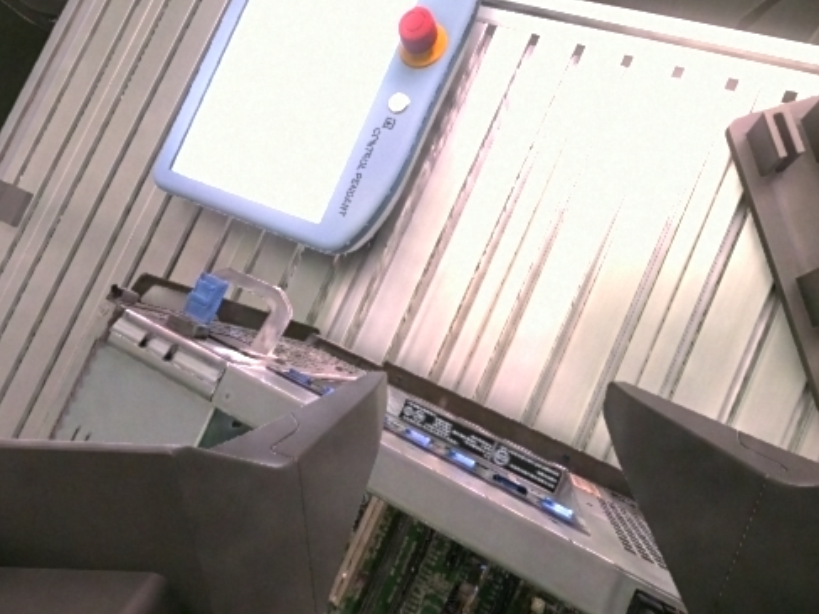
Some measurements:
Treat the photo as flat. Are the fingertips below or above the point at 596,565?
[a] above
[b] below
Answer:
[a]
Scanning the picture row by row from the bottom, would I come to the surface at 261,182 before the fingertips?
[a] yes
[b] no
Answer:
[b]
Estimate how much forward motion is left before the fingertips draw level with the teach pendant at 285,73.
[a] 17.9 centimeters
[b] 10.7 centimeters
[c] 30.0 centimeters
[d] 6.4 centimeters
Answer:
[c]
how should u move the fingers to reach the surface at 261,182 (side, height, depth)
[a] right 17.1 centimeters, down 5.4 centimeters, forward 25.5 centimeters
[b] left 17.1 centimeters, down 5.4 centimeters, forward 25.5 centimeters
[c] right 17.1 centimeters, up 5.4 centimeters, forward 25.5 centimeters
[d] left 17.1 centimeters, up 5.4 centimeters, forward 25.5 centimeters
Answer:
[d]
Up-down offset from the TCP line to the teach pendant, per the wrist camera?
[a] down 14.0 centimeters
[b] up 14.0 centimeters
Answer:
[b]
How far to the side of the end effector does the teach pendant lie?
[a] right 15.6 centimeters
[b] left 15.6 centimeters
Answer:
[b]
